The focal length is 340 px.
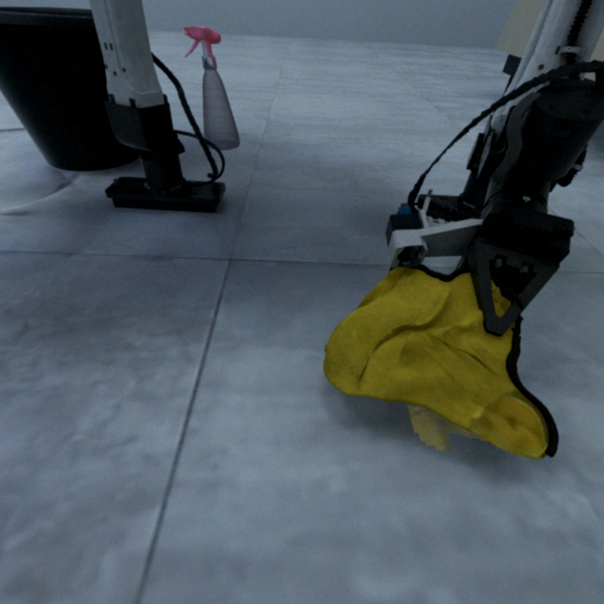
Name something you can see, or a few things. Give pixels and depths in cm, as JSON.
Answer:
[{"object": "spray bottle", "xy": [217, 116], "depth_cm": 80.0}, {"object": "yellow cloth", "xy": [395, 333], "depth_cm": 29.6}]

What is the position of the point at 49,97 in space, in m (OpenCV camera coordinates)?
(-0.445, -0.362, 0.604)

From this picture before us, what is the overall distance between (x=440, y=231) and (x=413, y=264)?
42mm

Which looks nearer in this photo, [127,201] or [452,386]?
[452,386]

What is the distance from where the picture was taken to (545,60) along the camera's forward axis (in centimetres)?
34.1

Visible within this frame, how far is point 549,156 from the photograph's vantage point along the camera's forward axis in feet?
0.97

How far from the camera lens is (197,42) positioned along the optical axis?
74.2 centimetres

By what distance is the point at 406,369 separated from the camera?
10.75 inches

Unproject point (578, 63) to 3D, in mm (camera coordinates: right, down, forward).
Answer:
(227, -196, 280)

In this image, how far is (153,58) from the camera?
1.679 feet

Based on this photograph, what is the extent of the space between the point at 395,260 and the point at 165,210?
0.45 m

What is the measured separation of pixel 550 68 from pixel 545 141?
118mm

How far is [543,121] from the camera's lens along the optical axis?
281 millimetres

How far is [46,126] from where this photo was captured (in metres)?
0.64

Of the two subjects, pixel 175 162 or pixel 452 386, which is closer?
pixel 452 386

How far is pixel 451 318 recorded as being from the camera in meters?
0.29

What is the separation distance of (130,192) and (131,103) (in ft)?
0.51

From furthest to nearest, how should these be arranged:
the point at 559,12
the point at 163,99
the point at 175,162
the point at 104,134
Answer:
the point at 104,134
the point at 175,162
the point at 163,99
the point at 559,12
